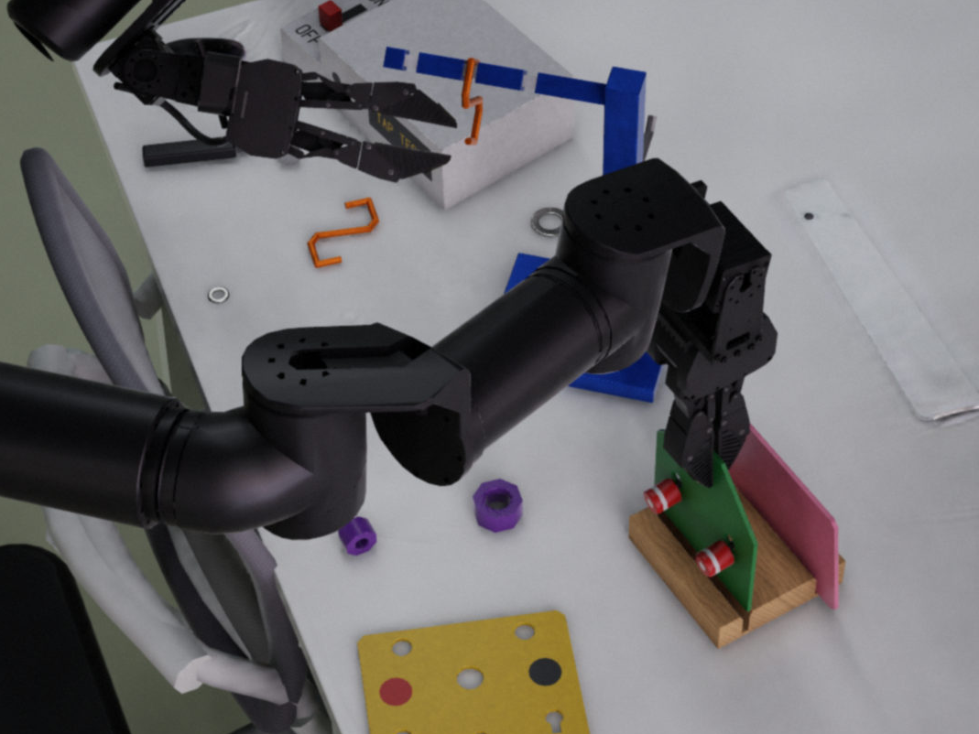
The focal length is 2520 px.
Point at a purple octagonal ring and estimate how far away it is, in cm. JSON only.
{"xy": [494, 491], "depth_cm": 211.4}
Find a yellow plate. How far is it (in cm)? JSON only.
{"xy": [516, 712], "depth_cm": 198.2}
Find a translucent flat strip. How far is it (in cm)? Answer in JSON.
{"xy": [865, 269], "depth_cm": 228.6}
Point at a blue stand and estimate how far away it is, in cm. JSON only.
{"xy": [621, 101], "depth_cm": 201.0}
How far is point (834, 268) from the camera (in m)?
2.289
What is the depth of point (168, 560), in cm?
239.8
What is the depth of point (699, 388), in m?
1.837
